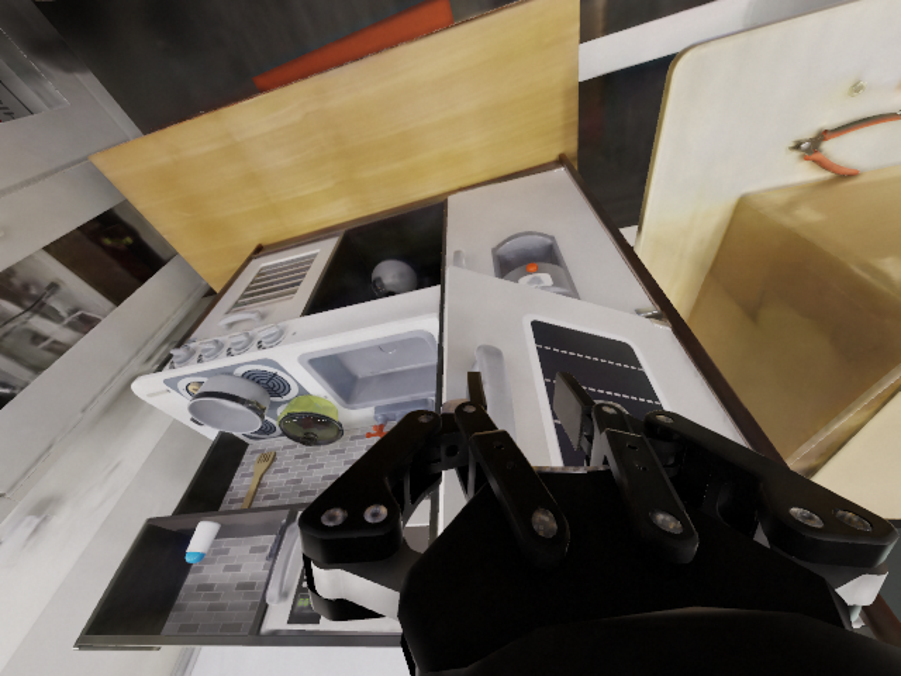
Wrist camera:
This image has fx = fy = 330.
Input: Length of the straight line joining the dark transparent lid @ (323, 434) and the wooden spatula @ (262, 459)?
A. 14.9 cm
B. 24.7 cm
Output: B
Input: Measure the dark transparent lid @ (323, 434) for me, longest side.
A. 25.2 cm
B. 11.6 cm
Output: B
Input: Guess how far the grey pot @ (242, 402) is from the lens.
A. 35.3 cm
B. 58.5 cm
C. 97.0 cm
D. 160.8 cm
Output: B
